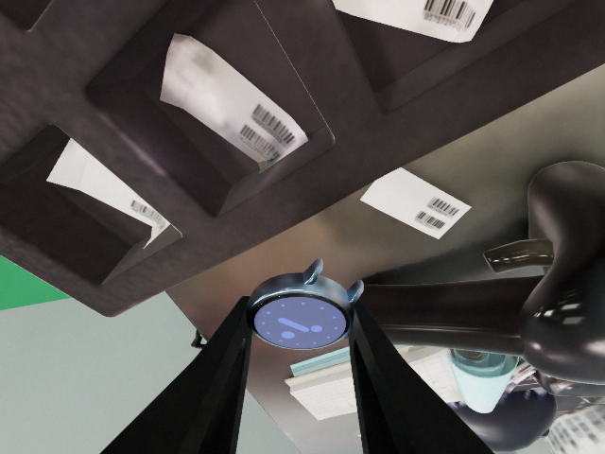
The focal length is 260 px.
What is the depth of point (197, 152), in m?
0.120
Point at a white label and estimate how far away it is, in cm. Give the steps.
Location: (413, 192)
Edge pixels: (404, 223), (426, 182)
Span in pixels = sqrt((426 - 404)^2 + (223 - 182)^2) = 47 px
Physical span: about 2.8 cm
Depth = focal length * physical span / span in pixels = 260 * 2.8 / 47 = 15.5 cm
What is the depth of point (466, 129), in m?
0.086
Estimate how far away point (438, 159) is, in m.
0.137
